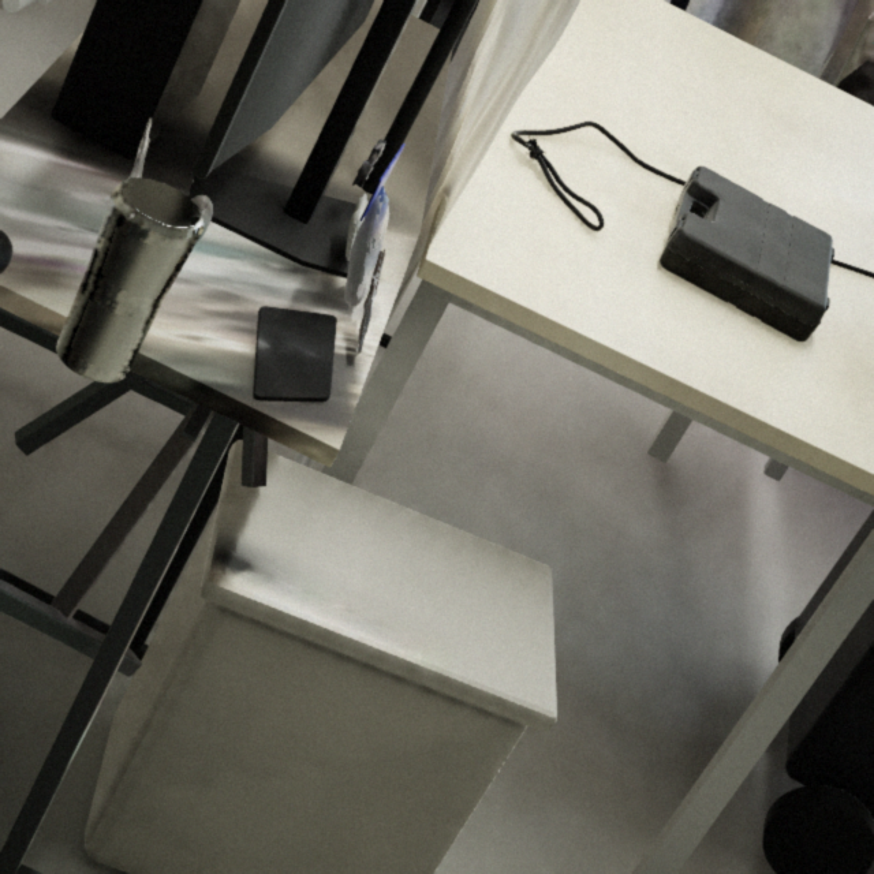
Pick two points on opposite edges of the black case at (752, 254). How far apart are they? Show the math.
Actual size ≈ 22.2 cm
Edges: (676, 213), (827, 295)
Size in pixels = √((827 - 676)² + (295 - 213)²) = 172 px
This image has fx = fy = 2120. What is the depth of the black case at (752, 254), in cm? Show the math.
Depth = focal length · actual size / size in pixels = 2120 · 22.2 / 172 = 273.6 cm
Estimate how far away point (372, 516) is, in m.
2.485
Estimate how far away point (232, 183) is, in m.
2.298
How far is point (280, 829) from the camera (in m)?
2.435
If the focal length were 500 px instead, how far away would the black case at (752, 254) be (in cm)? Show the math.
Depth = focal length · actual size / size in pixels = 500 · 22.2 / 172 = 64.5 cm
